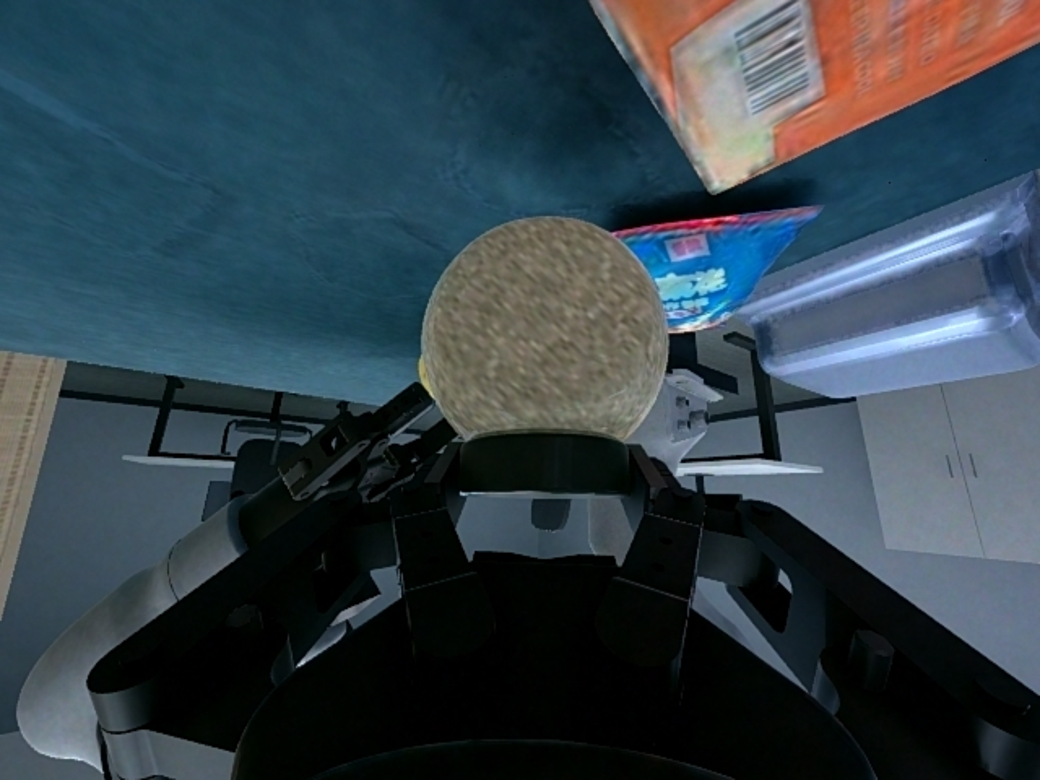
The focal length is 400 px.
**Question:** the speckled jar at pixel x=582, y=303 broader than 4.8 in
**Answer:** No.

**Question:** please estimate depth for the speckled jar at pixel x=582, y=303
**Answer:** 12.6 cm.

